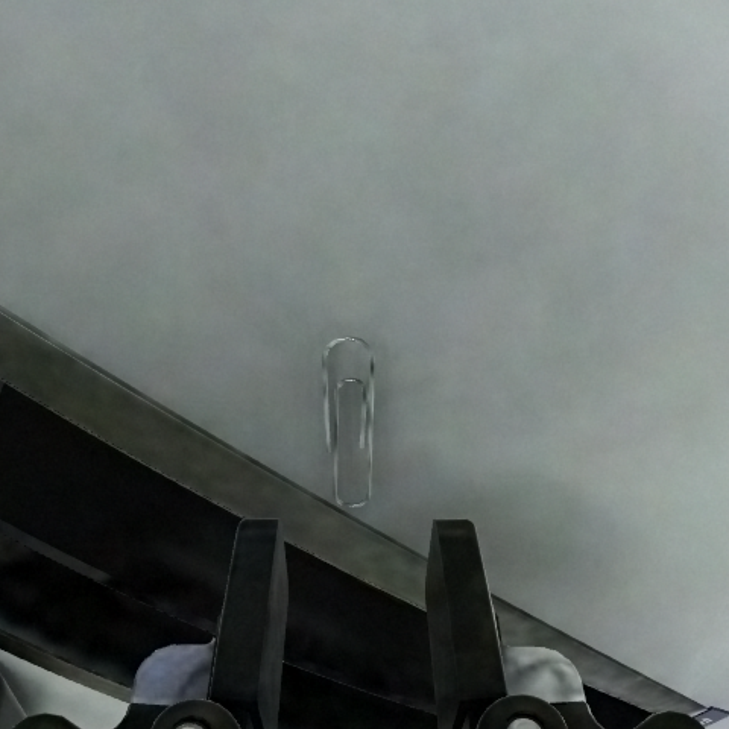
Work out which of the surface at (x=143, y=310) and the surface at (x=406, y=504) is closer to the camera.
A) the surface at (x=406, y=504)
B) the surface at (x=143, y=310)
-> B
What distance is there between the surface at (x=228, y=58) and the surface at (x=641, y=88)? Round it.
-> 0.06 meters
So how far away from us is the surface at (x=368, y=350) in this picture?
A) 0.21 meters
B) 0.11 meters
C) 0.73 meters
D) 0.39 meters
-> B
How far off is the surface at (x=641, y=88) from whoever took this picture?
A) 0.04 meters
B) 0.08 meters
C) 0.33 meters
D) 0.17 meters
-> B
Along the viewing direction, how far away is the surface at (x=231, y=9)?
A) 0.08 meters
B) 0.03 meters
C) 0.12 meters
D) 0.05 meters
-> A
How far is it from the surface at (x=143, y=310) over to the surface at (x=231, y=9)?
A) 0.03 meters
B) 0.06 meters
-> B
How far is the surface at (x=696, y=97) from me, looking through this camera?
A) 0.04 meters
B) 0.08 meters
-> B
What's the depth to the surface at (x=228, y=58)?
A) 0.17 meters
B) 0.08 meters
-> B
